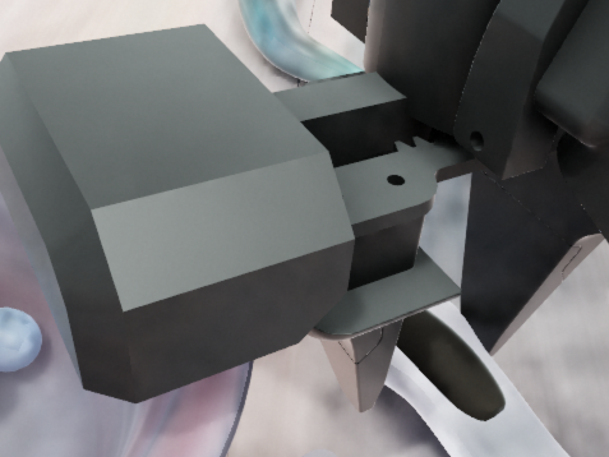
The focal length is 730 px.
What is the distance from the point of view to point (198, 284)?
0.093 metres

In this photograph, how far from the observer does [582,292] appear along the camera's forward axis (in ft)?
0.822

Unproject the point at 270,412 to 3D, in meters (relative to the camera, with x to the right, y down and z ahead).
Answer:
(-0.010, 0.052, 0.203)

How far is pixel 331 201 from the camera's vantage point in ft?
0.333

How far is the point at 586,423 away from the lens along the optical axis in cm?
21.0

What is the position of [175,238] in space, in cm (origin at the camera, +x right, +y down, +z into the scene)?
(-1.6, 0.1, 9.2)

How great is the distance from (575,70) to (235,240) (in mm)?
50

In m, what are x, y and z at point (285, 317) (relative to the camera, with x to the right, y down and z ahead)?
(-0.003, 0.013, 0.105)

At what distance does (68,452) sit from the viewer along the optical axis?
0.178 metres

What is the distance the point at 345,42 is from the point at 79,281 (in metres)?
0.291

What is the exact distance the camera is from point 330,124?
0.123 m

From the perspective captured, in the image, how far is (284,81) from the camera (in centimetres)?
32.9

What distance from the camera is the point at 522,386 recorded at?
0.716ft

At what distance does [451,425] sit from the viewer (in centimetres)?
17.4
